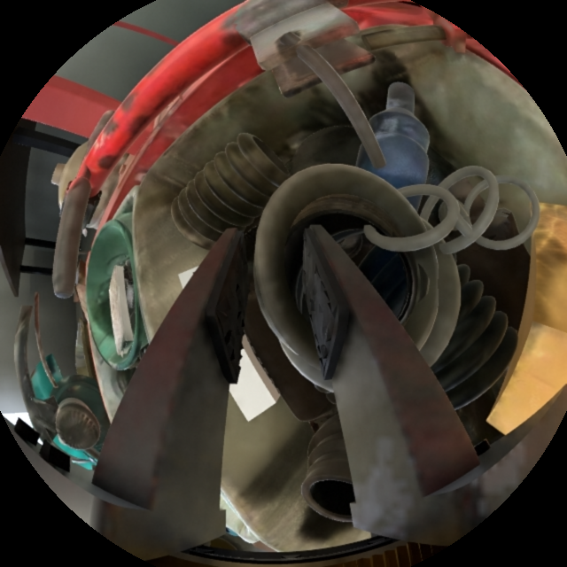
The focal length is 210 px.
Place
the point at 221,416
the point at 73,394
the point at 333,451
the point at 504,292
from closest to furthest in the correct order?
the point at 221,416 < the point at 504,292 < the point at 333,451 < the point at 73,394

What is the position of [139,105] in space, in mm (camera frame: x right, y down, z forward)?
(-113, -139, 99)

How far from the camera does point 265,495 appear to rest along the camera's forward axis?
0.451 ft

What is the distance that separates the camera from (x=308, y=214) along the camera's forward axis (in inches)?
3.72

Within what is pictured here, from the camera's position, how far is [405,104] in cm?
13.3

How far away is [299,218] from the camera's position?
9.4 centimetres

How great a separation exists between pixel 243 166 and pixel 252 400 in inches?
8.21

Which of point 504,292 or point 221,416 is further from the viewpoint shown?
point 504,292

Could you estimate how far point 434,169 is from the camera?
0.17 m

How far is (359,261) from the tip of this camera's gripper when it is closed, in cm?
18.0

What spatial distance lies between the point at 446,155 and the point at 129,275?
50.1 cm

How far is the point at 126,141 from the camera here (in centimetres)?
12.4

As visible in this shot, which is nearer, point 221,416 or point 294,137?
point 221,416

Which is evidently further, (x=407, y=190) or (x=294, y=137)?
(x=294, y=137)

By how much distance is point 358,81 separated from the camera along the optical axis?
151 millimetres

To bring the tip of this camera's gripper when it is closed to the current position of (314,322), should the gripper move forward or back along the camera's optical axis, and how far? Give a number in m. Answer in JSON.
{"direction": "back", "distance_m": 0.020}

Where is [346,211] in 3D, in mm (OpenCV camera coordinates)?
(32, -36, 99)

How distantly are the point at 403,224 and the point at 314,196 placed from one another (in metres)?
0.04

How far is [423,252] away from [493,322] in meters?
0.09

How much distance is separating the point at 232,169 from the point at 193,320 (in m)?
0.20

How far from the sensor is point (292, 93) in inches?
3.90

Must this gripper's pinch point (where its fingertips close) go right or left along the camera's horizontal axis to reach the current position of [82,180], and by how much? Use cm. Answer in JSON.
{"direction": "left", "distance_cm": 18.1}

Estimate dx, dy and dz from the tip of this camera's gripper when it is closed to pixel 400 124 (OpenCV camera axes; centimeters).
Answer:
(10.0, -12.3, 4.6)

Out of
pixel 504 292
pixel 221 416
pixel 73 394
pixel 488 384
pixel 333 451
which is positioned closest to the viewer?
pixel 221 416

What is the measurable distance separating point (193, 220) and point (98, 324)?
13.06 inches

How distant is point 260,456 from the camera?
16.2 centimetres

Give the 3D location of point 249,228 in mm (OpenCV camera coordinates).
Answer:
(-52, -84, 316)
